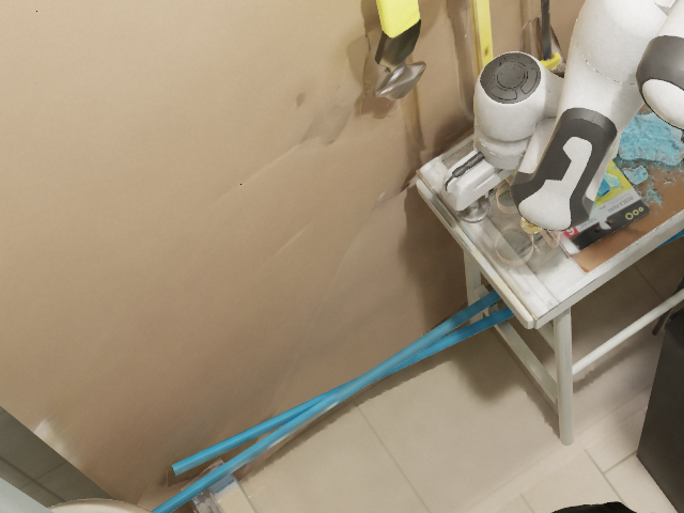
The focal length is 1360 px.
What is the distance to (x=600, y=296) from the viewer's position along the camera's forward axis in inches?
103.90

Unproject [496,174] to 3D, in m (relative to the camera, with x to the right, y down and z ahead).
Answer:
(0.201, -0.106, 1.770)

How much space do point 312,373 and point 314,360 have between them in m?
0.05

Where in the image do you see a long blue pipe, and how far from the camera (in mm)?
(367, 377), 2320 mm

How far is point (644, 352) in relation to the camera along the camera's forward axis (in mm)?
2584

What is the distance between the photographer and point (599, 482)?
2.50 meters

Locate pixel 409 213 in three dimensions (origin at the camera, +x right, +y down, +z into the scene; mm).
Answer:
(108, -69, 2176)

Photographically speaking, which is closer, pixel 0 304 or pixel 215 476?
pixel 0 304

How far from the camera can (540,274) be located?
6.175ft

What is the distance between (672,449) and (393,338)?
0.58 meters

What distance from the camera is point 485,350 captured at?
103.51 inches

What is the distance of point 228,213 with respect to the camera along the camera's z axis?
5.903 ft

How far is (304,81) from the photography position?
5.462 feet

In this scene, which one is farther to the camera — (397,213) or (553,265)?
(397,213)

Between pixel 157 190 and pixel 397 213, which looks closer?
pixel 157 190

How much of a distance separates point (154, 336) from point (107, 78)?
1.950 feet

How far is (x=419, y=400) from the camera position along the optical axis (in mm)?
2609

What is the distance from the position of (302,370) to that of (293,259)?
411 millimetres
